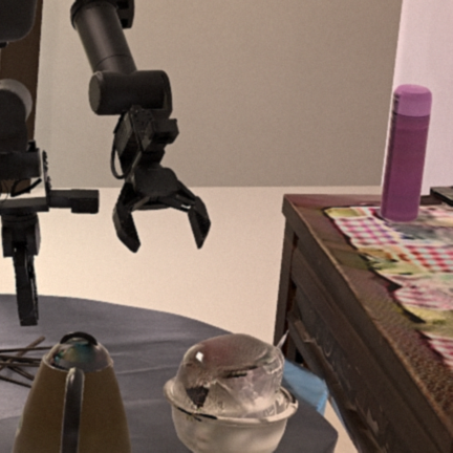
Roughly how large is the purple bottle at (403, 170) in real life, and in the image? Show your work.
Physical span ≈ 15.6 cm
Endpoints: (397, 221), (409, 128)
Apparent span = √((409 − 397)² + (221 − 128)²) = 94 px
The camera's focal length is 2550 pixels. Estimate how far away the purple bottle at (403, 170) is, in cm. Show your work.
Depth = focal length × physical span ÷ apparent span = 2550 × 15.6 ÷ 94 = 423.2 cm
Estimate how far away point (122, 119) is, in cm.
425.6
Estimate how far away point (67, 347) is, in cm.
350.6
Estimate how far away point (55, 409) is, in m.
3.49
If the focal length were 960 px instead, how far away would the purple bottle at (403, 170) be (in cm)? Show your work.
Depth = focal length × physical span ÷ apparent span = 960 × 15.6 ÷ 94 = 159.3 cm
